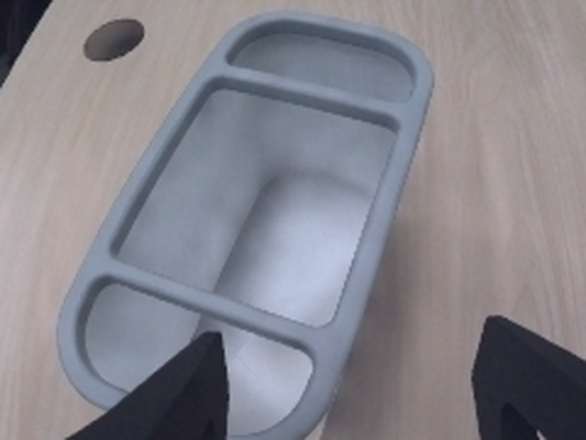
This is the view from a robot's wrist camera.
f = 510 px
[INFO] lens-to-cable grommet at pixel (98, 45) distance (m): 0.348
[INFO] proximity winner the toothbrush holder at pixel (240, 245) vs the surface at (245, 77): surface at (245, 77)
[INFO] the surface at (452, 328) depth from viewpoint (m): 0.231
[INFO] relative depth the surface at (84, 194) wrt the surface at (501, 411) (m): 0.215
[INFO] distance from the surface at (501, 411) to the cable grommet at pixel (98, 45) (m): 0.368
